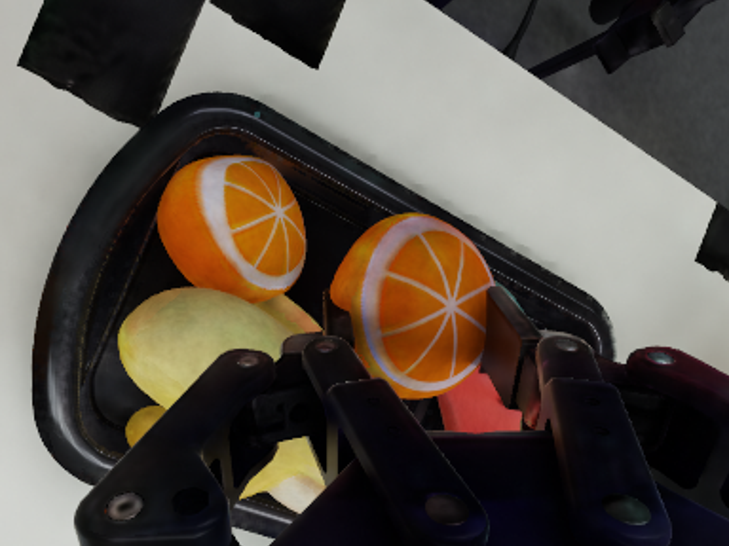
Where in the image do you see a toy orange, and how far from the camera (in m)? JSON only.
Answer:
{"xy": [407, 328], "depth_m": 0.148}

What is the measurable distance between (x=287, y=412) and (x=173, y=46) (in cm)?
16.3

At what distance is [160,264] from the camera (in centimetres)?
20.9

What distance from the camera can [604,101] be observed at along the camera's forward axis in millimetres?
1351

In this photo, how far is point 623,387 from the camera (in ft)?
0.411

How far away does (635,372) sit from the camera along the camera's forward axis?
0.126m

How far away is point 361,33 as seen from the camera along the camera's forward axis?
0.812 feet

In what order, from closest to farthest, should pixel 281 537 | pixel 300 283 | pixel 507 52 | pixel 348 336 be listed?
pixel 281 537 → pixel 348 336 → pixel 300 283 → pixel 507 52

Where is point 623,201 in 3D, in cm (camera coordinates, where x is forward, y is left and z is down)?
(31.2, -13.4, -3.5)

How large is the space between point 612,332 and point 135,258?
22.0cm

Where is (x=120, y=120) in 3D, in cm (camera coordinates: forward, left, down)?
(20.5, 9.5, -5.8)

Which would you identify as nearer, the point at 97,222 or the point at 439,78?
the point at 97,222

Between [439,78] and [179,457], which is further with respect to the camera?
[439,78]

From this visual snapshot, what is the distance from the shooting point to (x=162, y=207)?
17.7 cm

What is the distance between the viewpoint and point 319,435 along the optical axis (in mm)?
128

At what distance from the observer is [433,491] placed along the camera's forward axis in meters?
0.077

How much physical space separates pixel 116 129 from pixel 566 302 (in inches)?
8.11

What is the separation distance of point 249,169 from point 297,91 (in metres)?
0.060
